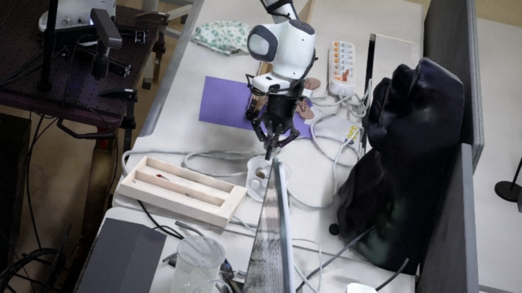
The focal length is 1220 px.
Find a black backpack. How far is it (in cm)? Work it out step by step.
Pixel: (399, 211)
Edges: (367, 261), (433, 61)
Apparent size = sqrt((433 - 367)^2 + (261 - 61)^2) = 211 px
Actual size: about 50.7 cm
Distance from the camera = focal length * actual size / apparent size = 1220 * 50.7 / 211 = 293.1 cm
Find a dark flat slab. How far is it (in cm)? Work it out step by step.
Pixel: (118, 266)
Edges: (92, 252), (154, 272)
Apparent size = sqrt((154 - 92)^2 + (272 - 252)^2) = 65 px
Actual size: about 14.6 cm
Distance from the camera = focal length * actual size / apparent size = 1220 * 14.6 / 65 = 274.0 cm
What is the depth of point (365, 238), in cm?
296.8
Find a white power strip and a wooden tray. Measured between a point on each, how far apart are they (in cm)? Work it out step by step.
White power strip: pixel (342, 67), depth: about 372.9 cm
Wooden tray: pixel (216, 202), depth: about 303.1 cm
Offset across the image: about 52.4 cm
Depth offset = 372.9 - 303.1 = 69.8 cm
Straight-line distance = sqrt(offset across the image^2 + depth offset^2) = sqrt(52.4^2 + 69.8^2) = 87.3 cm
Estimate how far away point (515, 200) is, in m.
3.34
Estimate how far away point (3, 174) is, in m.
3.55
